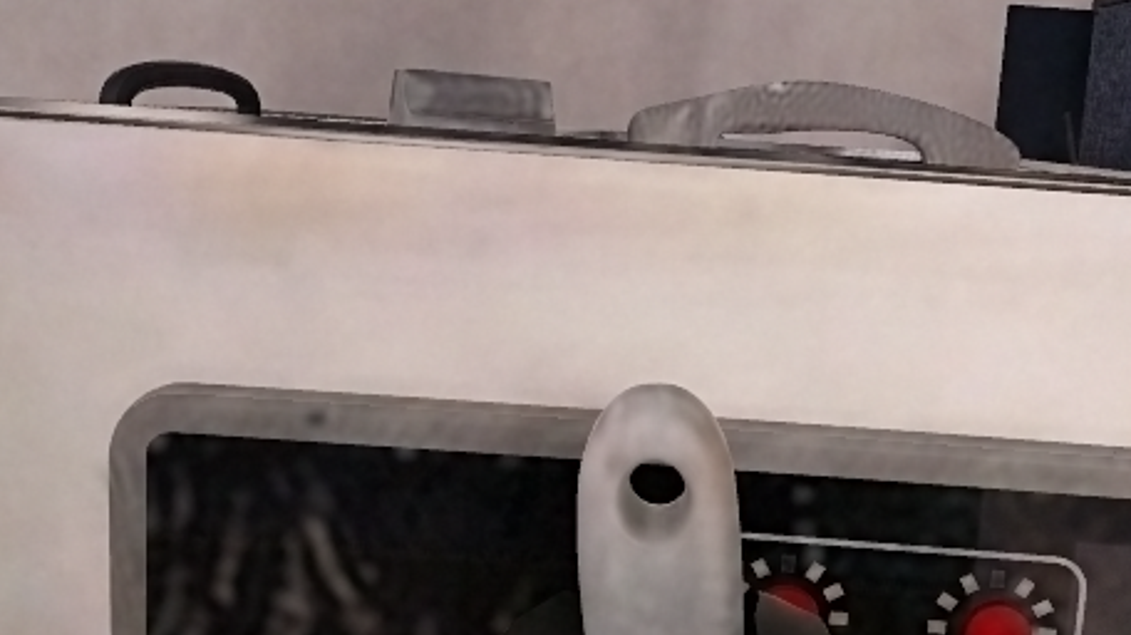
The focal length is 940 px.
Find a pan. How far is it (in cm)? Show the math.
Position in the image: (653, 556)
Edge pixels: (580, 605), (743, 605)
Size in the image = 743 - 580 = 163 px
True size ≈ 1.9 cm
Depth = focal length * true size / size in the image = 940 * 1.9 / 163 = 11.0 cm
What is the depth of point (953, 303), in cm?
16.2
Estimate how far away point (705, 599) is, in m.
0.108
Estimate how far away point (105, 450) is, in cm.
16.7
